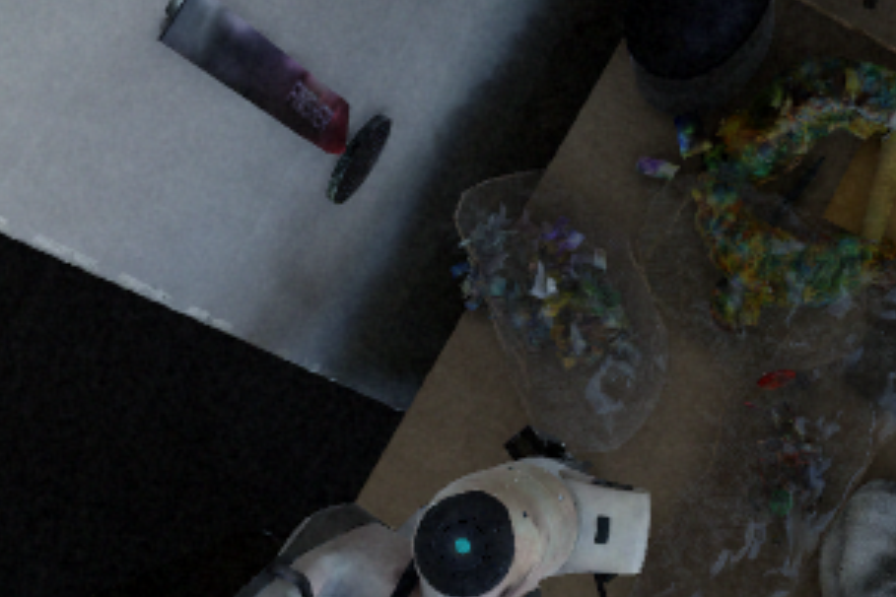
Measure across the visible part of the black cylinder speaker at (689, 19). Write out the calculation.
Physical size ≈ 12.4 cm
Edge pixels: (624, 19), (774, 19)
Size in pixels = 774 - 624 = 150 px
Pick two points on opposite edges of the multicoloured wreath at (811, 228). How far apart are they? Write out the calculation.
Physical size ≈ 18.3 cm
Edge pixels: (744, 109), (851, 297)
Size in pixels = √((851 - 744)² + (297 - 109)²) = 216 px
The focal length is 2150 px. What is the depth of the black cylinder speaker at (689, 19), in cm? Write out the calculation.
Distance from the camera = focal length × physical size / size in pixels = 2150 × 12.4 / 150 = 177.7 cm
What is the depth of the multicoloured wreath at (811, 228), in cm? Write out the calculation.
Distance from the camera = focal length × physical size / size in pixels = 2150 × 18.3 / 216 = 182.2 cm
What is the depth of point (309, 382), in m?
2.58
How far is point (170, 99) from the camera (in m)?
1.24
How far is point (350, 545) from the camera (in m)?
1.49
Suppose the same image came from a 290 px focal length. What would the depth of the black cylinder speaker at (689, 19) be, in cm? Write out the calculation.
Distance from the camera = focal length × physical size / size in pixels = 290 × 12.4 / 150 = 24.0 cm
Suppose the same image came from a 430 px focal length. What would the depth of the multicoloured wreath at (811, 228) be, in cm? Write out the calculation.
Distance from the camera = focal length × physical size / size in pixels = 430 × 18.3 / 216 = 36.4 cm
